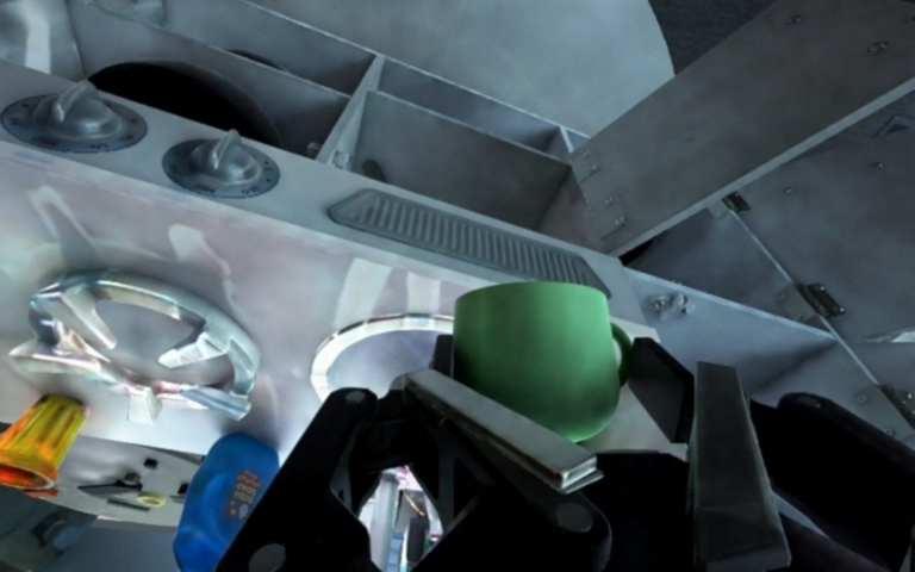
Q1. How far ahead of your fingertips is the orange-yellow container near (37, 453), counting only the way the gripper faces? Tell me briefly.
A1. 9.0 centimetres.

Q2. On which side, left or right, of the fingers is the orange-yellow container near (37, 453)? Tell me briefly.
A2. Going by the photo, left.

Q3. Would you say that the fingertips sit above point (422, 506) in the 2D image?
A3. Yes.

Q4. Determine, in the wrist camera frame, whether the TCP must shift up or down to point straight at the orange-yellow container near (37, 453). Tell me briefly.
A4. Move the hand down.

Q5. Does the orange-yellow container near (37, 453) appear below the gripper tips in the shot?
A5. Yes.

